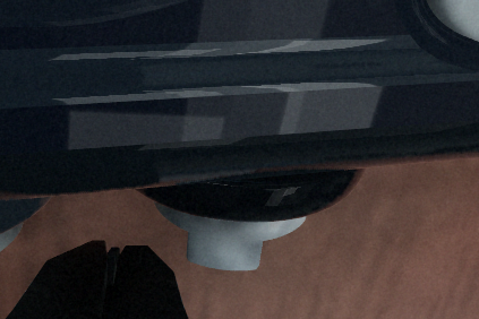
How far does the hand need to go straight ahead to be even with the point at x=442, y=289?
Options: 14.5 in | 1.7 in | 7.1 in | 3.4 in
1.7 in
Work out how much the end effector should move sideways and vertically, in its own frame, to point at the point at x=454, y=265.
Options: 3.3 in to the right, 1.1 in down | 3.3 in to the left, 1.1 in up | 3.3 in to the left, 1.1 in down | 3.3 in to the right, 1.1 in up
3.3 in to the right, 1.1 in down
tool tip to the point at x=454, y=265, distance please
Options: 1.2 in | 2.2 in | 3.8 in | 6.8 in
3.8 in
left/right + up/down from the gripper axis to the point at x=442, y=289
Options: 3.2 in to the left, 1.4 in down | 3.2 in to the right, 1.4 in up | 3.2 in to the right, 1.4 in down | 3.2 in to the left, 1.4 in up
3.2 in to the right, 1.4 in down
